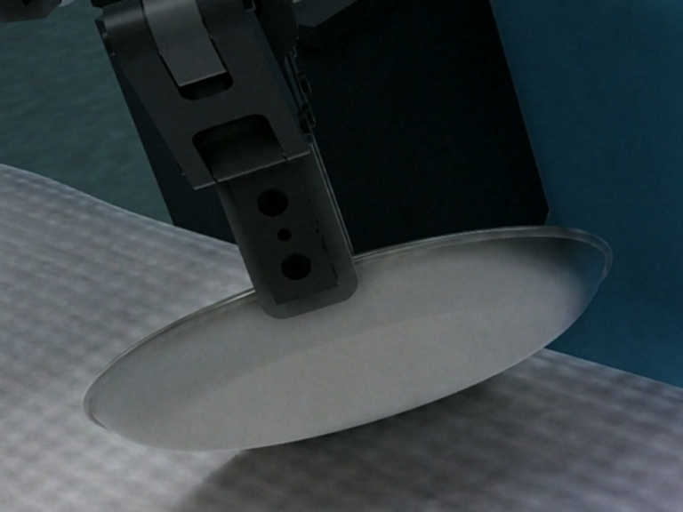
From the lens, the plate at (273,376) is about 47.1 centimeters away.
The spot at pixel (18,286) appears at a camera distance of 70.0 centimeters.
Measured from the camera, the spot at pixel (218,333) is 44.9 centimeters away.
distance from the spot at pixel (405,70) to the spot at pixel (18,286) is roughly 23.1 centimeters
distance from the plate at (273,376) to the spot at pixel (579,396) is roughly 10.6 centimeters
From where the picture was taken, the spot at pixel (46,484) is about 58.2 centimeters away.
